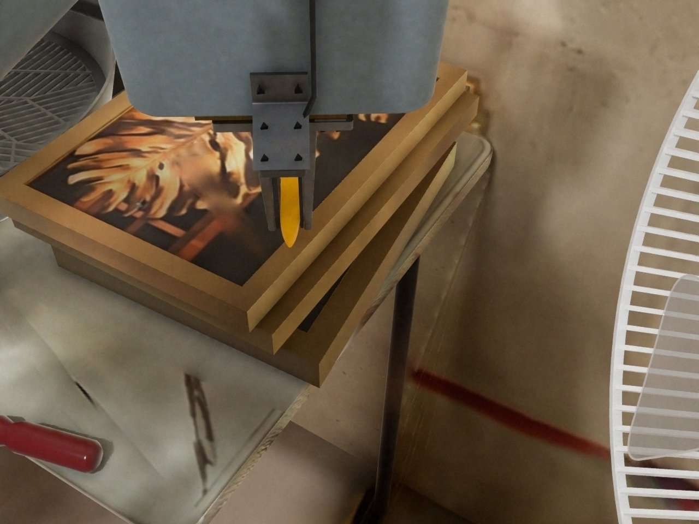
closer to camera (the red screwdriver @ <37, 446> vs the spot at pixel <608, 483>): The red screwdriver @ <37, 446>.
closer to camera (the spot at pixel <603, 285> vs the spot at pixel <67, 376>): The spot at pixel <67, 376>.
closer to camera (the spot at pixel <124, 135> vs the spot at pixel <662, 159>): The spot at pixel <662, 159>.
closer to camera (the spot at pixel <255, 23> vs the spot at pixel <512, 20>): The spot at pixel <255, 23>.
dist the red screwdriver @ <37, 446> to the spot at pixel <255, 23>: 30.8 cm.
line length the spot at pixel <662, 159> to the spot at pixel <603, 285>: 34.5 cm.
